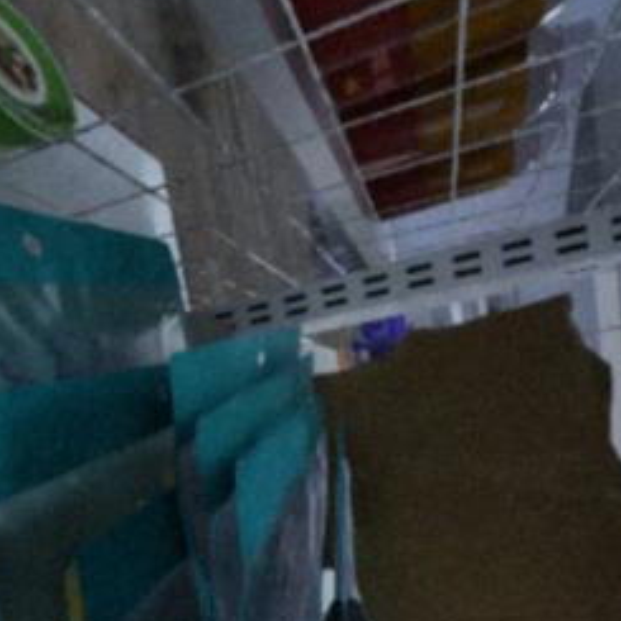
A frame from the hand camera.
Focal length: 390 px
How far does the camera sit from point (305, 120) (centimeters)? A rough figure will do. Approximately 27 centimeters.
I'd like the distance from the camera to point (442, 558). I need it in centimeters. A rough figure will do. Approximately 26 centimeters.
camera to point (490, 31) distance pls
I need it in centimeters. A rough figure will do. Approximately 28 centimeters.
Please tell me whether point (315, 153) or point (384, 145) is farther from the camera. Point (384, 145).
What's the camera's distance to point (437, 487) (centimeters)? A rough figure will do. Approximately 27 centimeters.
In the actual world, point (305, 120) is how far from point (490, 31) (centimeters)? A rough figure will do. Approximately 12 centimeters.
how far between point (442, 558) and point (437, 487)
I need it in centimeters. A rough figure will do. Approximately 6 centimeters.
